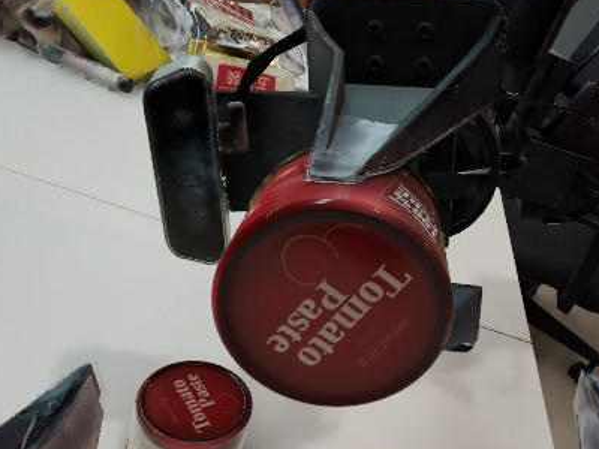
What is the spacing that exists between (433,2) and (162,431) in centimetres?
20.5

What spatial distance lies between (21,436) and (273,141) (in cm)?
16.2

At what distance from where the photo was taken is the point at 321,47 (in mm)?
176

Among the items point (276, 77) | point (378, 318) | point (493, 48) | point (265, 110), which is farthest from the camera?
point (276, 77)

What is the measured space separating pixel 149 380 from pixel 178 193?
0.344 ft

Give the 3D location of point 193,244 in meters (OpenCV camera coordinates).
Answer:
(-0.039, 0.008, 0.234)

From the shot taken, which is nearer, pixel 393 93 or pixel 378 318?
pixel 378 318

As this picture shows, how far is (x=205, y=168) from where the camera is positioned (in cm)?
22.3

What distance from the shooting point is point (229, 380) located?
0.966 ft

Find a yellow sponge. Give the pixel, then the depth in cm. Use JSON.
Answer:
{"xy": [99, 12], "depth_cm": 68.0}

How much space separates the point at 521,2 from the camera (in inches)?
9.26

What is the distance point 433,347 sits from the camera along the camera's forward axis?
123mm

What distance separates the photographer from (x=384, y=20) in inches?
6.92

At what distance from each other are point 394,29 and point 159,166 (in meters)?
0.099

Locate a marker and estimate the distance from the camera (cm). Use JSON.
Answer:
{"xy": [105, 77], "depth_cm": 66.5}

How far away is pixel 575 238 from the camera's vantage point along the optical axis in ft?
5.018

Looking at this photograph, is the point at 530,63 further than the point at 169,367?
No

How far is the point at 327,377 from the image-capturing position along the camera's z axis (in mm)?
131

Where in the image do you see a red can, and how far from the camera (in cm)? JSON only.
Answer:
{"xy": [361, 327], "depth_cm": 12.4}

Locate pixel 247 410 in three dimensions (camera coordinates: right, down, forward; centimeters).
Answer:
(-2.3, 8.8, 27.9)
